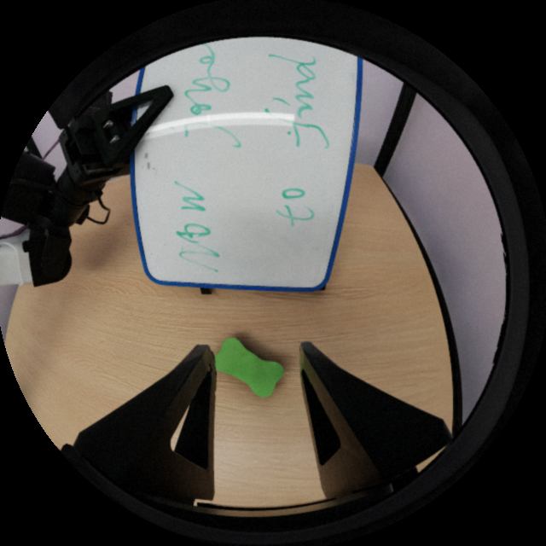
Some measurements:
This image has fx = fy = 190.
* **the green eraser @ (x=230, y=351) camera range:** 18.1 cm
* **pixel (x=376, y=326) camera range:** 21.4 cm
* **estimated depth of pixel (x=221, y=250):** 18.2 cm
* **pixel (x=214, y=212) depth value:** 16.2 cm
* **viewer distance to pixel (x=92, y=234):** 28.8 cm
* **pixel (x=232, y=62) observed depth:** 8.9 cm
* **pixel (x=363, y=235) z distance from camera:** 28.8 cm
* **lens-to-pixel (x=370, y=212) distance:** 31.9 cm
